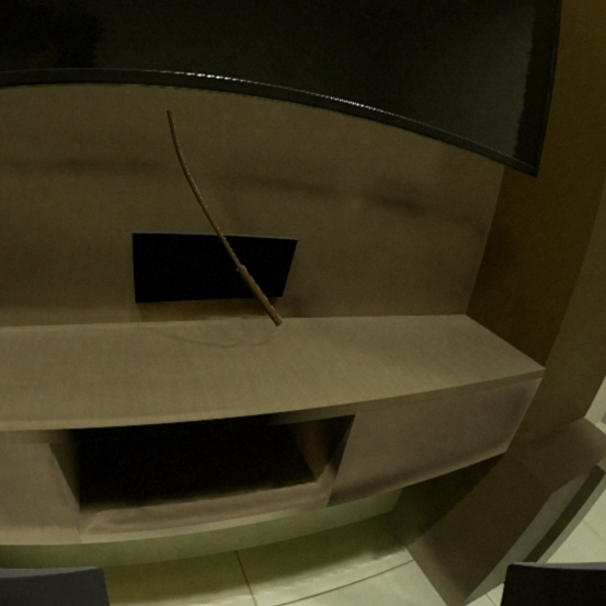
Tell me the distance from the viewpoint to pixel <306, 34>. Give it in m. 0.365 metres
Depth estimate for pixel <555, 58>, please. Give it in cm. 49.2 centimetres
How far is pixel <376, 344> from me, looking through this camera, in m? 0.603 metres
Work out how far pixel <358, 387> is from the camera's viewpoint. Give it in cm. 48.1 centimetres
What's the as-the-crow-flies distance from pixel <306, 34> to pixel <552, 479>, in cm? 84.0 centimetres
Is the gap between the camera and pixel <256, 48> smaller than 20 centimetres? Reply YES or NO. NO
